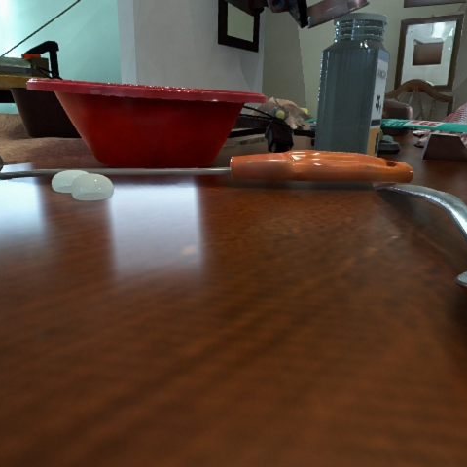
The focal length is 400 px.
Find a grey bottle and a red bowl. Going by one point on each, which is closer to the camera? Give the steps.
Grey bottle: pixel (348, 75), depth ≈ 29.0 cm
Red bowl: pixel (110, 120), depth ≈ 21.9 cm
Depths: 21.9 < 29.0
Answer: red bowl
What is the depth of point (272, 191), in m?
0.203
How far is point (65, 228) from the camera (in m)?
0.135
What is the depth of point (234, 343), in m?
0.074
